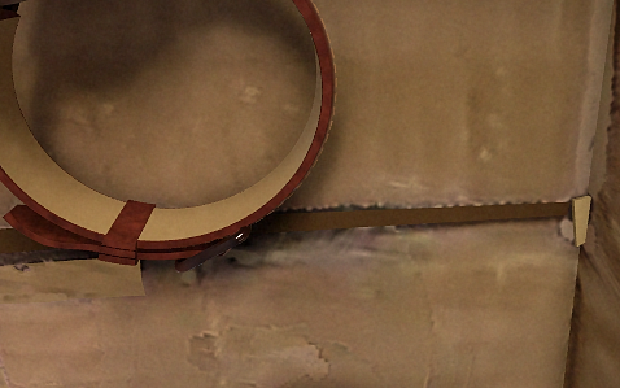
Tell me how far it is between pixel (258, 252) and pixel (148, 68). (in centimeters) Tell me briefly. ~3.9cm
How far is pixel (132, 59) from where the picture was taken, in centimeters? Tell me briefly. Maybe 8.6cm.
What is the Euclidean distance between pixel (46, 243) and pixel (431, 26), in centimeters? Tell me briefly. Roughly 7.4cm in a straight line.
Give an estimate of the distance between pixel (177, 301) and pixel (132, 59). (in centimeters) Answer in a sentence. I get 4.7cm.
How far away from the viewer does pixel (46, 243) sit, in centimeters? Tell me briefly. Somewhere near 7.9cm.
